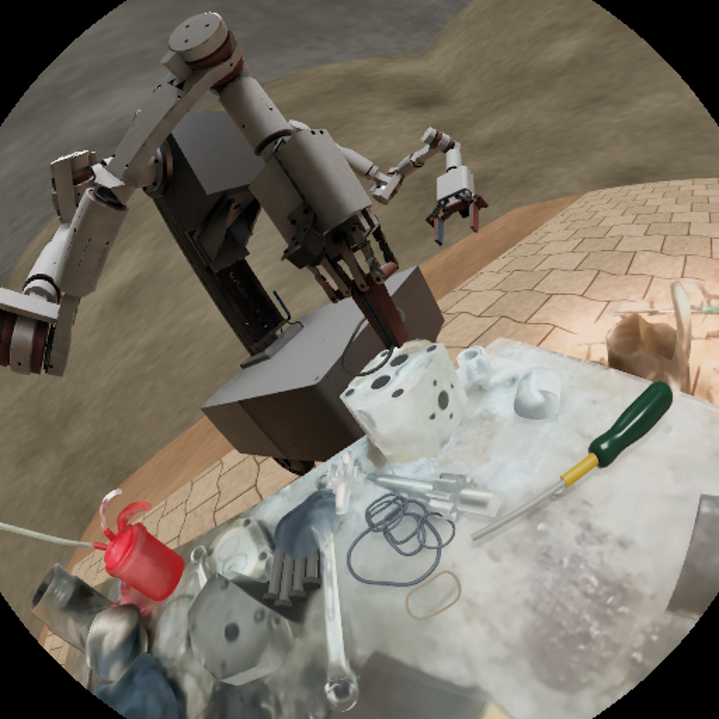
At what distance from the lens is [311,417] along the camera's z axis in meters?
0.513

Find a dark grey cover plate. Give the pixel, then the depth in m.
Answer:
(250,625), 0.167 m

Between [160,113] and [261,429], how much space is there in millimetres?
626

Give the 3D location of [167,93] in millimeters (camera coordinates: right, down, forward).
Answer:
(-159, -221, 135)

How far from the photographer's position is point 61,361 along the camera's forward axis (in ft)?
0.667

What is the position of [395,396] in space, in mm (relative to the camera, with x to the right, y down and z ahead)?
(33, 35, 273)

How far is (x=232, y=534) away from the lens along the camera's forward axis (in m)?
0.306

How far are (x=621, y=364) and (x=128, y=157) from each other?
87.5 centimetres

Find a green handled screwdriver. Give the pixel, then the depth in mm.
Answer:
(598,452), 157 mm

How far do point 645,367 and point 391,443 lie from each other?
0.559 metres

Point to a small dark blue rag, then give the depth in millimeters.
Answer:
(309, 531), 245 millimeters

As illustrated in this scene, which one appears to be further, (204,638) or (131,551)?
(131,551)

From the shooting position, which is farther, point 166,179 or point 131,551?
point 166,179

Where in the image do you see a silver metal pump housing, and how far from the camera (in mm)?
[400, 416], 268 mm

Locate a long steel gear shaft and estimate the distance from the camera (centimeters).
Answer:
(447, 503), 21.0 centimeters

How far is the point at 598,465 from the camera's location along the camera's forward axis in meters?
0.160

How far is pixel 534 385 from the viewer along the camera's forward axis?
0.233m

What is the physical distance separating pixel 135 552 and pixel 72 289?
0.320 m

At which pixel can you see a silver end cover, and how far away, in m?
(242,541), 0.288 m

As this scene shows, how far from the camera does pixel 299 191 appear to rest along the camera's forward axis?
20.2 centimetres

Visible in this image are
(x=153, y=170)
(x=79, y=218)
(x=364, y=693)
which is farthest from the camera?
(x=153, y=170)

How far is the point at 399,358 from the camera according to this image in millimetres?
335

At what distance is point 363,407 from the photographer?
0.277 metres
